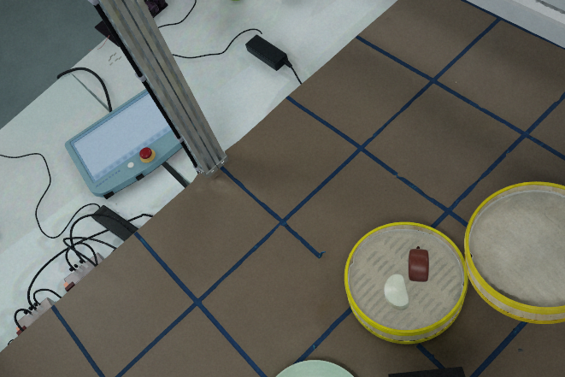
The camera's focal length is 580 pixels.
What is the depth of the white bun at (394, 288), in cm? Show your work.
True span: about 6.4 cm
Endpoints: (391, 275), (400, 310)
Apparent span = sqrt((400 - 391)^2 + (310 - 275)^2) = 36 px
Distance from the camera = focal length * true span / apparent span = 580 * 6.4 / 36 = 103.1 cm
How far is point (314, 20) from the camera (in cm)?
161.1
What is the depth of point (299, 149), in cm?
132.1
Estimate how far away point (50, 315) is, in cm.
127.2
